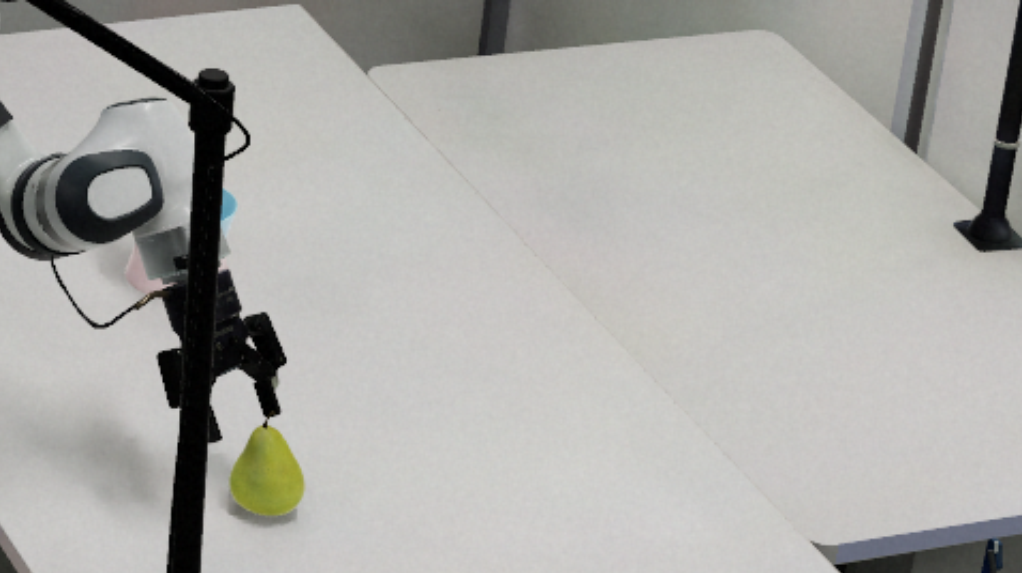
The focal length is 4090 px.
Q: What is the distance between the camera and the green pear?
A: 418 centimeters
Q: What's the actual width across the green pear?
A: 8 centimeters
